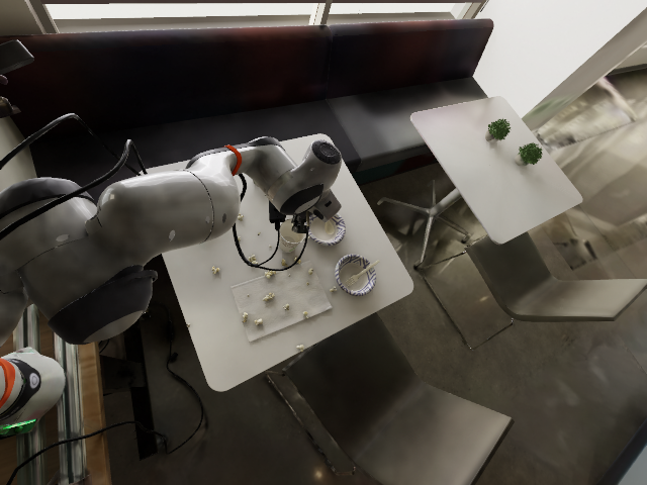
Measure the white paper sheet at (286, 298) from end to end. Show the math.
True size ~ 28.1 cm
Edge pixels: (239, 314), (322, 286)
Size in pixels = sqrt((322 - 239)**2 + (314 - 286)**2) = 88 px
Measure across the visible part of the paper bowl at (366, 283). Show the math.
True size ~ 14.8 cm
Edge pixels: (355, 254), (355, 296)
Size in pixels = 296 - 254 = 42 px
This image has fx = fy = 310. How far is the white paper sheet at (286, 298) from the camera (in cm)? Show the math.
Distance from the camera = focal length * true size / size in pixels = 310 * 28.1 / 88 = 99.0 cm
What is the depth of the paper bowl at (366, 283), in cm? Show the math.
Distance from the camera = focal length * true size / size in pixels = 310 * 14.8 / 42 = 109.2 cm
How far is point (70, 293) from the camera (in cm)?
33.7
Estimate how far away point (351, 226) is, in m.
1.17
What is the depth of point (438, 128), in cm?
154.2
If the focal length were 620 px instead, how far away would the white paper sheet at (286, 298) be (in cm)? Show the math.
Distance from the camera = focal length * true size / size in pixels = 620 * 28.1 / 88 = 198.0 cm
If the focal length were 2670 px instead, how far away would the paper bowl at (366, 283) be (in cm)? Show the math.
Distance from the camera = focal length * true size / size in pixels = 2670 * 14.8 / 42 = 940.9 cm
